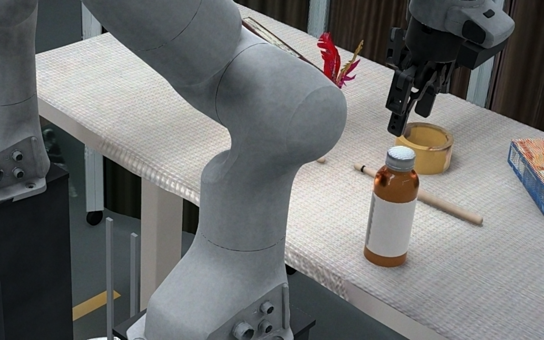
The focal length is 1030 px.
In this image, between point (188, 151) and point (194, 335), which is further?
point (188, 151)

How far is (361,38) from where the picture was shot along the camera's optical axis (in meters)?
2.307

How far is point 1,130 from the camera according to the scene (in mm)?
1527

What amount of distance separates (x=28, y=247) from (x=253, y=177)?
603mm

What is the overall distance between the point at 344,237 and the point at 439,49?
35.9 centimetres

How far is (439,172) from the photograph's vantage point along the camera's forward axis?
1.719 m

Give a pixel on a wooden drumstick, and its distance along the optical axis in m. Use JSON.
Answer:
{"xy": [439, 202], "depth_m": 1.622}

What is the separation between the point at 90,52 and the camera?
6.641 ft

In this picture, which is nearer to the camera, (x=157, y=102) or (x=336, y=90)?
(x=336, y=90)

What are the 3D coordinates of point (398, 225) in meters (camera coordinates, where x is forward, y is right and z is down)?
(1.442, 0.176, 0.077)

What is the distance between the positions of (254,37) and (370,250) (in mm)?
432

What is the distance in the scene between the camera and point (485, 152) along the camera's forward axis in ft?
5.882

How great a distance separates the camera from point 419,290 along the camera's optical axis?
1.436 metres

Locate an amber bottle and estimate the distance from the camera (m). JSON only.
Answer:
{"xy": [401, 199], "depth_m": 1.422}

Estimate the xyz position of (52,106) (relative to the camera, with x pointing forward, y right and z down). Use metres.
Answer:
(1.828, -0.389, -0.113)

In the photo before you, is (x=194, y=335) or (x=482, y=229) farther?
(x=482, y=229)

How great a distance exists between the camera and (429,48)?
4.279 feet

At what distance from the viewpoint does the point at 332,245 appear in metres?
1.514

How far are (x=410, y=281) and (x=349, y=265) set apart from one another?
90 millimetres
